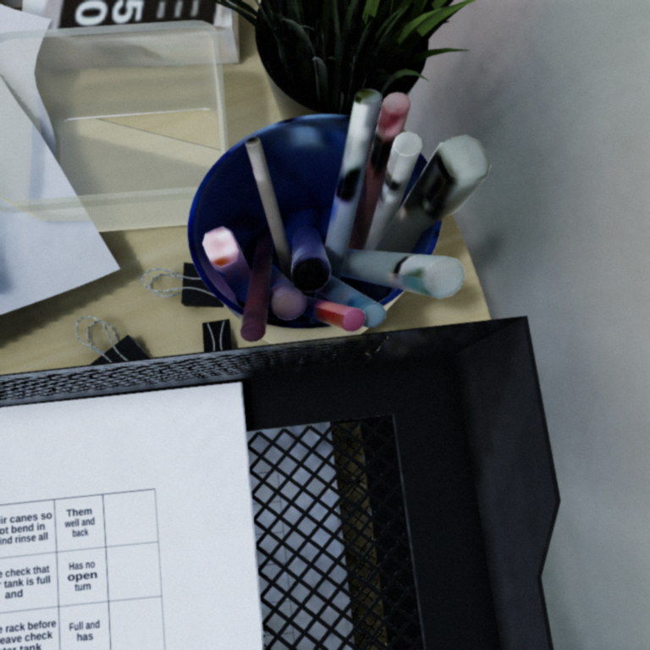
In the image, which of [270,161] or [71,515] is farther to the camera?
[270,161]

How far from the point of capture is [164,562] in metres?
0.167

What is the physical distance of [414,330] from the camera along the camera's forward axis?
127 millimetres

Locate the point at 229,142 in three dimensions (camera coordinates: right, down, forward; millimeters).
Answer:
(-57, -110, 341)

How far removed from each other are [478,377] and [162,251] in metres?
0.223

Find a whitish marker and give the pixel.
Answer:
(411, 270)

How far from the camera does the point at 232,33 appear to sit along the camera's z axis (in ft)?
1.058

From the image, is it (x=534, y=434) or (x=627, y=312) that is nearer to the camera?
(x=534, y=434)

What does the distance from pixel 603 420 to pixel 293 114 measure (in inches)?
9.63

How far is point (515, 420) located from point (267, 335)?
157 mm

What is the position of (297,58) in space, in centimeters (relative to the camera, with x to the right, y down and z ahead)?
(-1.3, -12.5, 26.6)

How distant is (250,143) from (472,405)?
139 millimetres

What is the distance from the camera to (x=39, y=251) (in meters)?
0.292

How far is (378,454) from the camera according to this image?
179 millimetres

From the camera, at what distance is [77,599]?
6.54 inches

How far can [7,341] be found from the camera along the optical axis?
318mm

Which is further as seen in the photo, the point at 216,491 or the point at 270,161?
the point at 270,161

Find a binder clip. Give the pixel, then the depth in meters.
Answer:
[193, 281], 0.318 meters

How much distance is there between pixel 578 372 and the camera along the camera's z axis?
347mm
